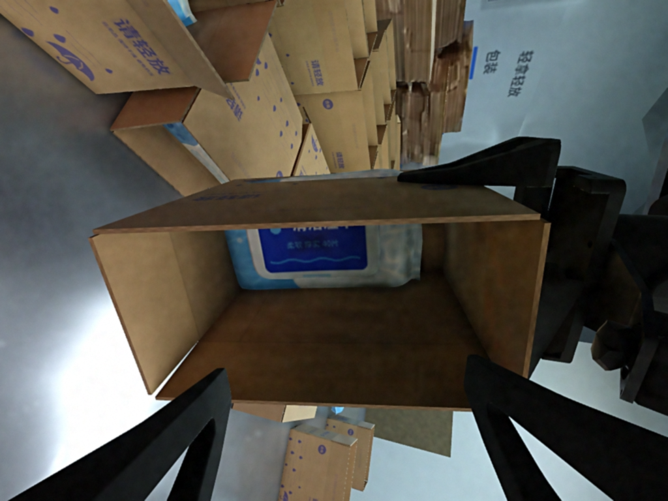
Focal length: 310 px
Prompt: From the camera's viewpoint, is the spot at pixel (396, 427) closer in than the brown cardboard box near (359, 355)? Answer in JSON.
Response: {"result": false}

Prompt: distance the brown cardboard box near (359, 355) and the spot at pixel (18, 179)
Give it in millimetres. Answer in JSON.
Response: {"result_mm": 264}

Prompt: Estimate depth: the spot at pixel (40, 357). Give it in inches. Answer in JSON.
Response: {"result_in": 10}

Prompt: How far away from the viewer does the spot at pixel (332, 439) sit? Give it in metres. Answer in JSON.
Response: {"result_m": 0.71}

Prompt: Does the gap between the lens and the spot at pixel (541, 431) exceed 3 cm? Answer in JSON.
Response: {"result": true}

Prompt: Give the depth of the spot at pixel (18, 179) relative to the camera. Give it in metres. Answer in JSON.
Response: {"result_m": 0.22}

